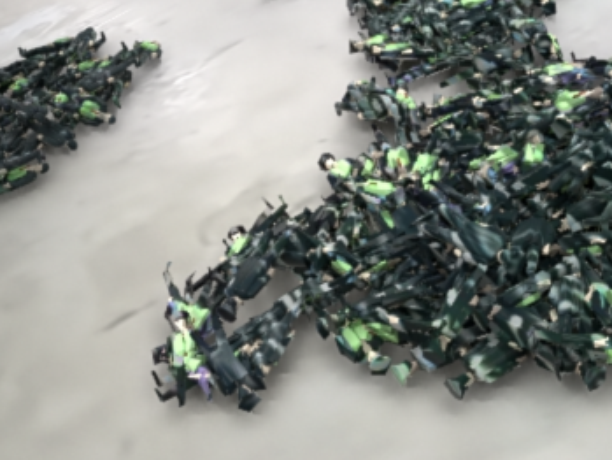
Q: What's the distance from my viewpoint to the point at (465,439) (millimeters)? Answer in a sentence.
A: I'd say 259 millimeters.
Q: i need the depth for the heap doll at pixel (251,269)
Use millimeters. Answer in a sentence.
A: It's 319 millimeters away.
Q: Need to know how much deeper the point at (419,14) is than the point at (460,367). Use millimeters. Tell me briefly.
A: 138 millimeters, approximately.
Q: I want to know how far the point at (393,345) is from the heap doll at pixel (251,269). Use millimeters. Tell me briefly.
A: Roughly 51 millimeters in a straight line.
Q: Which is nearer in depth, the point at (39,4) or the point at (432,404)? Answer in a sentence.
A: Pretty sure it's the point at (432,404).
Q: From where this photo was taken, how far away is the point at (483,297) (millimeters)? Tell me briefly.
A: Maybe 281 millimeters.
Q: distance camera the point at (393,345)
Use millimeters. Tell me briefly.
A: 296 millimeters, roughly.
